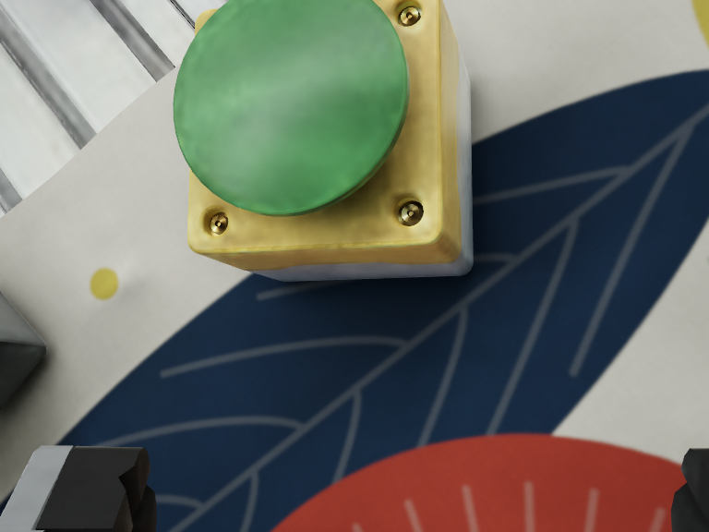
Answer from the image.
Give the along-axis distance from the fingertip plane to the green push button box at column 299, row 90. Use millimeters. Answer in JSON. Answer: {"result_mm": 98}
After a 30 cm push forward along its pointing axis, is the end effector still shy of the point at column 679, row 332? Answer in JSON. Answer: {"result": false}
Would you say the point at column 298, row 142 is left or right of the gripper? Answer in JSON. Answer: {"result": "left"}
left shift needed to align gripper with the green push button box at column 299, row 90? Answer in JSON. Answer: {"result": true}
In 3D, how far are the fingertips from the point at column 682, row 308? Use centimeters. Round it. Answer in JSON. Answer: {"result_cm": 16}
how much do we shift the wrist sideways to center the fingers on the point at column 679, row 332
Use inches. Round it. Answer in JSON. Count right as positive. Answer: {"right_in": 4}
